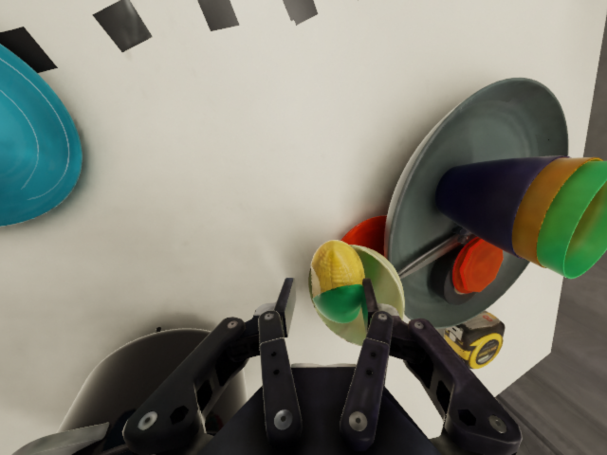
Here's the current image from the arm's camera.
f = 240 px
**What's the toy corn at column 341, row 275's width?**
3.8 cm

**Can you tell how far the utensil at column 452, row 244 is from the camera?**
25.4 cm

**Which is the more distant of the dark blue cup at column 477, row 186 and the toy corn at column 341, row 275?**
the dark blue cup

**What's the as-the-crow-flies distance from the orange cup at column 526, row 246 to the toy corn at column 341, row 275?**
12.5 cm

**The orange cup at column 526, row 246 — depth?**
15.9 cm

